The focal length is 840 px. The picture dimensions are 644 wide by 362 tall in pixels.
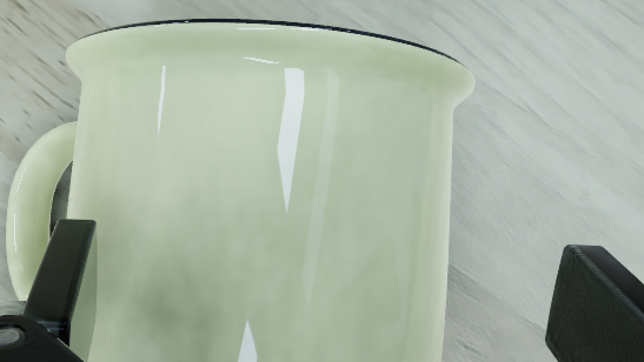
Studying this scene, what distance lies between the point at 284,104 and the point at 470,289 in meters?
0.11

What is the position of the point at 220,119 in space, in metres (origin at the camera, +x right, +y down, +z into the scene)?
(-0.019, -0.012, 0.157)

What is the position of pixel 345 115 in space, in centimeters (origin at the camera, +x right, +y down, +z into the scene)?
(0.4, -1.3, 16.1)

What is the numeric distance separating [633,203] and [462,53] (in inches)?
2.53

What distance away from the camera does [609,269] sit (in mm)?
154

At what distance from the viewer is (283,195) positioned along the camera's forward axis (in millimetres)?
156

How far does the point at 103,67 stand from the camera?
0.17m

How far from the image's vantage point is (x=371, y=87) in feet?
0.54

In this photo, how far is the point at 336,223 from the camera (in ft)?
0.52

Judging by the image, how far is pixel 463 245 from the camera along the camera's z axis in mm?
251

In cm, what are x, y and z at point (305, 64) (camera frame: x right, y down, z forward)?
(-0.3, -2.2, 15.9)

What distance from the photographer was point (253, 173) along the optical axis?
156 millimetres

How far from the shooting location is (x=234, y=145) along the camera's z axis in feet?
0.51

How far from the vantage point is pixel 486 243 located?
0.825ft
